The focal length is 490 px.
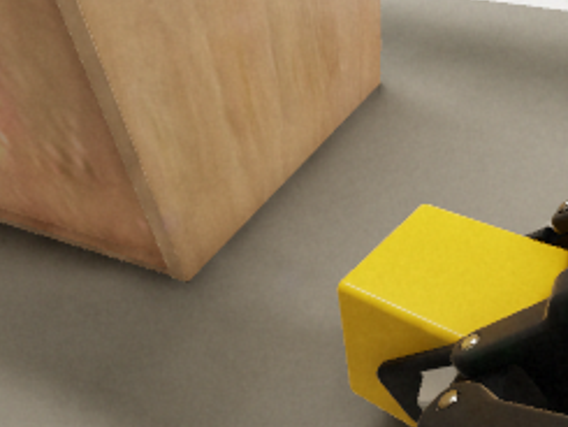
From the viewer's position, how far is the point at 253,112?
273 millimetres

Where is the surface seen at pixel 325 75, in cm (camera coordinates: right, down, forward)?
(3.2, -8.6, 33.5)

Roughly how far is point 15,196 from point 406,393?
0.258 metres

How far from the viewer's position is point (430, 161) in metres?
0.315

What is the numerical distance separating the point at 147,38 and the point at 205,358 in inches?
5.02

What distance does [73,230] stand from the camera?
29.2cm

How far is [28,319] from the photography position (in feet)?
0.809

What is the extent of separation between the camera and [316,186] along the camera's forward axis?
1.009 ft

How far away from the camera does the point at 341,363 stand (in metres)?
0.195

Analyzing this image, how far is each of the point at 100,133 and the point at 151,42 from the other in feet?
0.148

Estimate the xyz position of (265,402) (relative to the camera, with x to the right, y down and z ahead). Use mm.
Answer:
(-5, 75, 186)

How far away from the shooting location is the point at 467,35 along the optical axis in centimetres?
49.3

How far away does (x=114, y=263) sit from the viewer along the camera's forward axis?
27.3cm

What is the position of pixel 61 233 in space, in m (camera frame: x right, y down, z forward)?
(-0.118, 0.015, 0.292)

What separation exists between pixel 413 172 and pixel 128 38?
17.9 cm

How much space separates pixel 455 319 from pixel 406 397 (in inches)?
1.19

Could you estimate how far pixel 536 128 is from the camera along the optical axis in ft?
1.087
